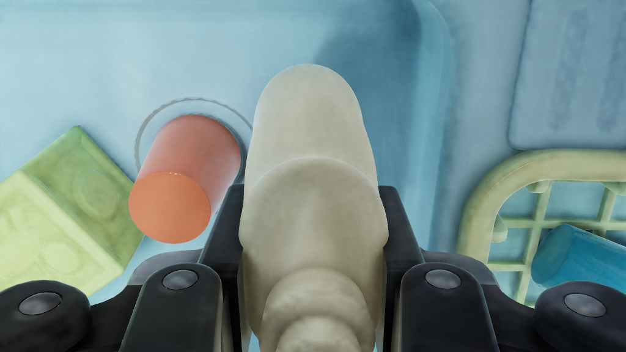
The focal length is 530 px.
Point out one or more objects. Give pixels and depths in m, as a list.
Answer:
- yellow dish rack (511,173): 0.173 m
- beige bottle (321,155): 0.098 m

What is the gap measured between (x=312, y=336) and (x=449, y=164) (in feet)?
0.390

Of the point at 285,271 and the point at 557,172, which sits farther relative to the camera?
the point at 557,172

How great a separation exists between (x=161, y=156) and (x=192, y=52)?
0.050m

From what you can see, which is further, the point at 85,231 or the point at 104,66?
the point at 104,66

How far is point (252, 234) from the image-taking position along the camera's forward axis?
0.089 m

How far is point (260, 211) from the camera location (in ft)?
0.290

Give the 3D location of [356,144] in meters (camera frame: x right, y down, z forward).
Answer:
(0.009, -0.006, 0.107)

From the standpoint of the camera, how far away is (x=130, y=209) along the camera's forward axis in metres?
0.197

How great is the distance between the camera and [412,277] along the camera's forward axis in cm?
7.8

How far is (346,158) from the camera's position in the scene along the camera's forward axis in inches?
3.94

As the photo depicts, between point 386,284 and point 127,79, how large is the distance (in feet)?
0.589

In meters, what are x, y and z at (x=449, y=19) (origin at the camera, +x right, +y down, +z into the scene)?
(0.042, -0.048, 0.162)

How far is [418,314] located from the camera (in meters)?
0.070

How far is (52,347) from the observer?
68 mm

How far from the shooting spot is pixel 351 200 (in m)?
0.088

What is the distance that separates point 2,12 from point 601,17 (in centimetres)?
22.1

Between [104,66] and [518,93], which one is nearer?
[518,93]
